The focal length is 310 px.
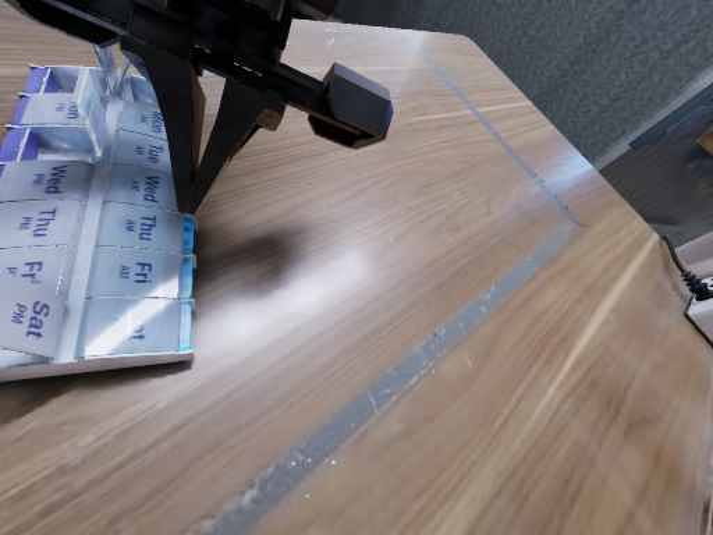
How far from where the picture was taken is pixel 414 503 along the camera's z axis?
0.669 feet

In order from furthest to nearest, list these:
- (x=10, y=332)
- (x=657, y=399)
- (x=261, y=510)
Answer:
(x=657, y=399) → (x=261, y=510) → (x=10, y=332)

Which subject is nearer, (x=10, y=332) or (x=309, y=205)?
(x=10, y=332)

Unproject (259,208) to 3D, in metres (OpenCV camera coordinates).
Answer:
(-0.083, -0.051, 0.267)

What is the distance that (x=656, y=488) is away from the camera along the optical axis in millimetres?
287

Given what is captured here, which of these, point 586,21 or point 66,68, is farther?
point 586,21

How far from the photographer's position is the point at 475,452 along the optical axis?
0.237m

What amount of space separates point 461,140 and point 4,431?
0.518 metres

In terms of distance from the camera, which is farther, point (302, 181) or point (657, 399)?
point (657, 399)

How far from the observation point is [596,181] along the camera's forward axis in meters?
0.572

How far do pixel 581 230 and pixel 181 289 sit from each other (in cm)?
52.4

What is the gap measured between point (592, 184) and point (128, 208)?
683 mm

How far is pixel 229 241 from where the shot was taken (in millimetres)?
241

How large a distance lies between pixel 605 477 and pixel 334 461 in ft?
0.816

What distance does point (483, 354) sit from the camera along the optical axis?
0.284m

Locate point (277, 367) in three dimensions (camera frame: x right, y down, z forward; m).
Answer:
(-0.054, 0.068, 0.212)

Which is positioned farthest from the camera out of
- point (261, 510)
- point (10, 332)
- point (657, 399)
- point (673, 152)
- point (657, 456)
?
point (673, 152)

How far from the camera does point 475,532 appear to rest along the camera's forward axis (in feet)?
0.689

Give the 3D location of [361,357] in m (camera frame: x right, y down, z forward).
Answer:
(0.004, 0.069, 0.238)

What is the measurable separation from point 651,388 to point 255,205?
468 millimetres

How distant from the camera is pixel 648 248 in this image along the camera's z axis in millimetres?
521

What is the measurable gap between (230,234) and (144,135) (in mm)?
91

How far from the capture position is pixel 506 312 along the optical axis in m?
0.321
